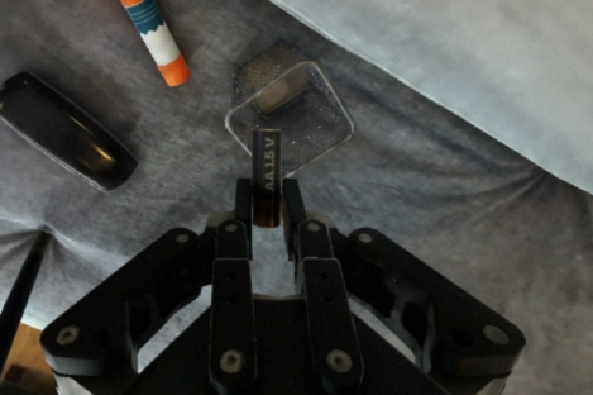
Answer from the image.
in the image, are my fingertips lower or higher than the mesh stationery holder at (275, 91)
lower
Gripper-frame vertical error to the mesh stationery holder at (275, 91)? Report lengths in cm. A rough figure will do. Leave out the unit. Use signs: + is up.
-2
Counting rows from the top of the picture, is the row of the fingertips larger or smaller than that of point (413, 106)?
larger
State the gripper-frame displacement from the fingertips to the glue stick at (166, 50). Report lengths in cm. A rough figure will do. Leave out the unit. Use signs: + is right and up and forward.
[-9, +4, +21]
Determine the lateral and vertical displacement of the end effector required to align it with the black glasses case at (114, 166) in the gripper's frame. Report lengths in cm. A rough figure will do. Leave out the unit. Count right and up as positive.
[-16, -10]
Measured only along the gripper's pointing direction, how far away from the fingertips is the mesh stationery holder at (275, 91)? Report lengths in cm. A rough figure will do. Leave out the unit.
26
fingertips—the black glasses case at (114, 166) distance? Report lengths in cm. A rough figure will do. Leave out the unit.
29
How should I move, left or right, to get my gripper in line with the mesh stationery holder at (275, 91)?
right
